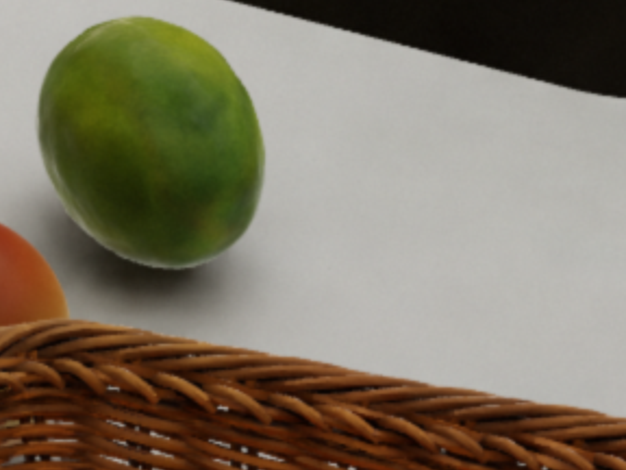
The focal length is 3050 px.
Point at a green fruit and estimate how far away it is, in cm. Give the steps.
Position in the image: (153, 90)
Endpoints: (94, 26), (210, 259)
Apparent size = √((210 - 94)² + (259 - 26)²) = 260 px
Actual size ≈ 7.6 cm
Depth = focal length · actual size / apparent size = 3050 · 7.6 / 260 = 89.2 cm
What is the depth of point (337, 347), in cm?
86.2
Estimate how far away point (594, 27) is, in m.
1.524
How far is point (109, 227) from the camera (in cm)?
86.6
